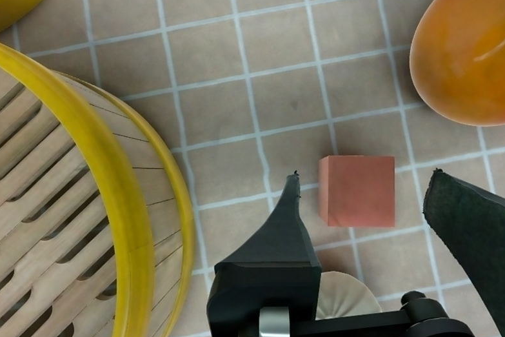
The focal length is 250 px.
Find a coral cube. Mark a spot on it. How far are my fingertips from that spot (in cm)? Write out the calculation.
Where the fingertips would meet: pixel (363, 189), depth: about 12.4 cm
Coral cube: pixel (346, 179), depth: about 12.6 cm
Ahead = object depth - fingertip depth = 12.6 - 12.4 = 0.2 cm
Right of the fingertips: about -0.7 cm
Down from the fingertips: about -0.4 cm
Distance = sqrt(ahead^2 + right^2 + down^2) = sqrt(0.2^2 + (-0.7)^2 + (-0.4)^2) = 0.8 cm
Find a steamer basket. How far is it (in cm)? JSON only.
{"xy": [134, 232], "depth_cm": 9.7}
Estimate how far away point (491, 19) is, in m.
0.101
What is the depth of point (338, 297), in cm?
12.7
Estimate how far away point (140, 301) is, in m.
0.097
